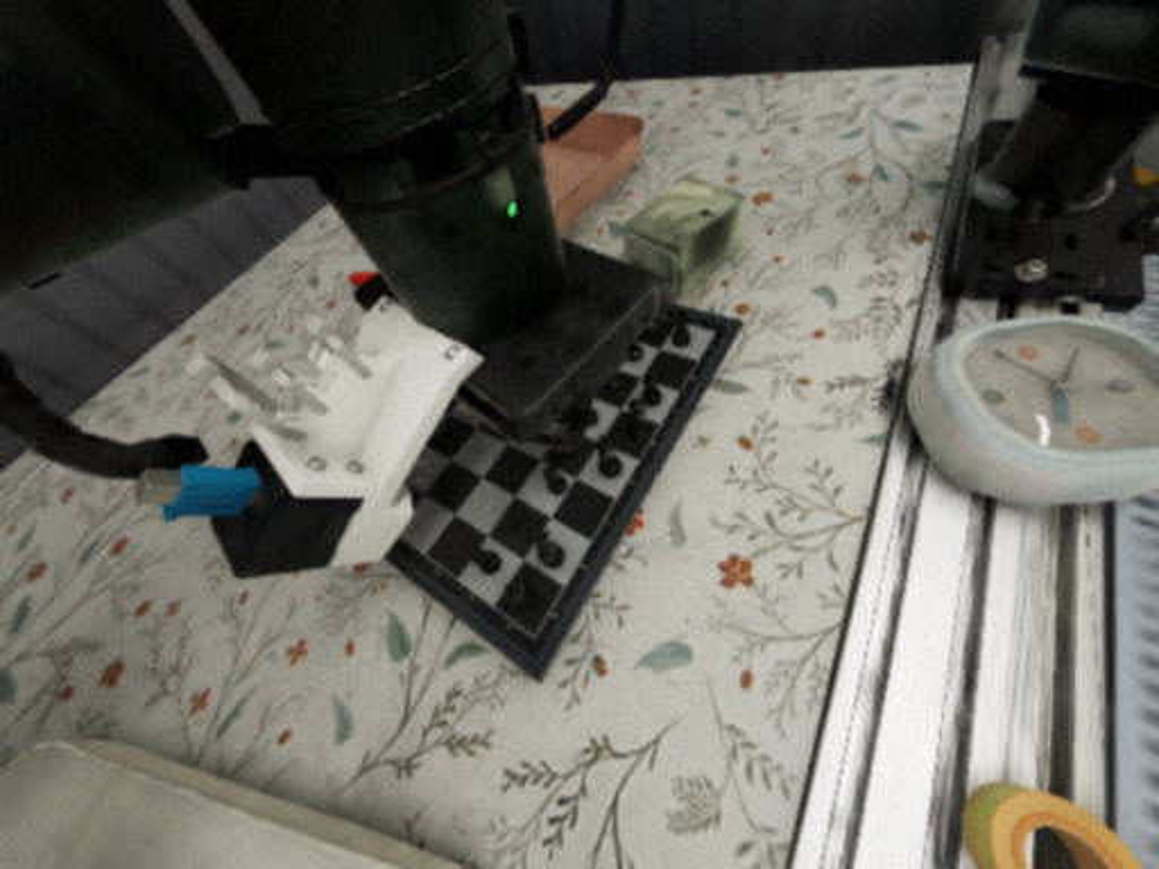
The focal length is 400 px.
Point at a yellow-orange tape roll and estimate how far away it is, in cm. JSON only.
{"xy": [1003, 829], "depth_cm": 13.7}
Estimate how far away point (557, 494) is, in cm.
23.2
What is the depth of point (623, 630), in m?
0.210
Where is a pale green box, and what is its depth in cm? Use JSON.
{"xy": [677, 247], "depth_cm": 28.6}
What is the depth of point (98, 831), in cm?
20.9
